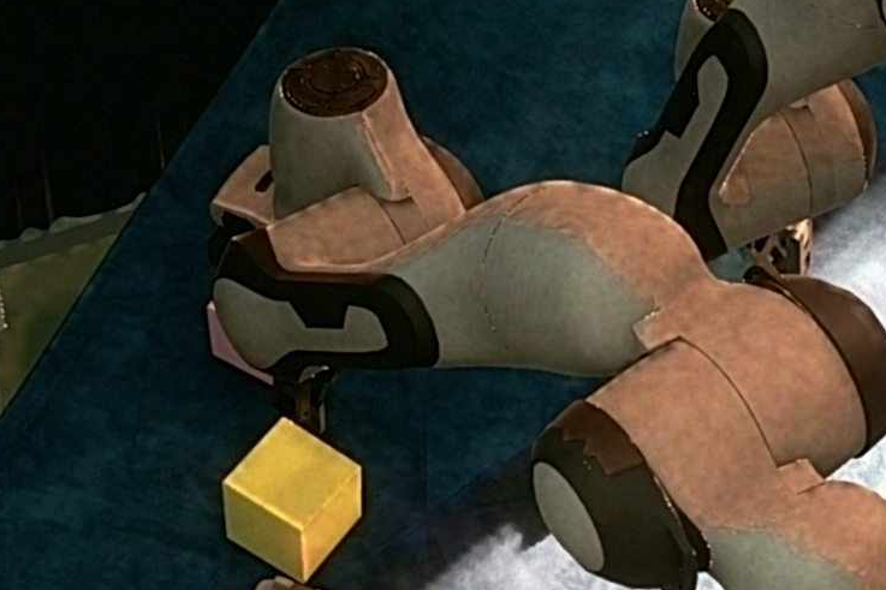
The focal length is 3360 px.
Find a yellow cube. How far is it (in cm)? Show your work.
Pixel: (310, 498)
Edges: (256, 554), (326, 444)
Size in the image = √((326 − 256)² + (554 − 444)²) = 130 px
Physical size ≈ 9.8 cm
Depth = focal length × physical size ÷ size in the image = 3360 × 9.8 ÷ 130 = 253.3 cm
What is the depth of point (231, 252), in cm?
211.1
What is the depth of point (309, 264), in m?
2.066
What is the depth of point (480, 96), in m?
2.724
